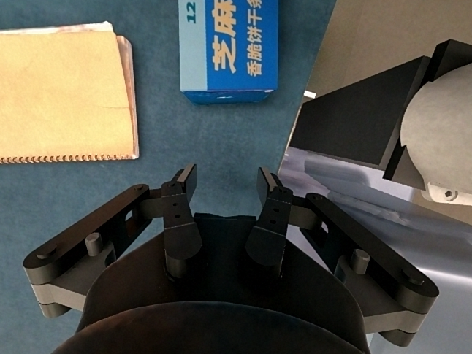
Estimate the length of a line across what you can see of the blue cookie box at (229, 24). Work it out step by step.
Physical size ≈ 9.4 cm
Edges: (179, 24), (278, 24)
Size in pixels = 278 − 179 = 99 px
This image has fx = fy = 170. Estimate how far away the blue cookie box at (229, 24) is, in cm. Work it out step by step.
Distance from the camera = focal length × physical size / size in pixels = 170 × 9.4 / 99 = 16.1 cm
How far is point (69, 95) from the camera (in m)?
0.20
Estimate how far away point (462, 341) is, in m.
0.21
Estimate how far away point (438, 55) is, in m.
0.20
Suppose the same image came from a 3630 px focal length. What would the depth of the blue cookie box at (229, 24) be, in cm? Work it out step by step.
Distance from the camera = focal length × physical size / size in pixels = 3630 × 9.4 / 99 = 344.7 cm
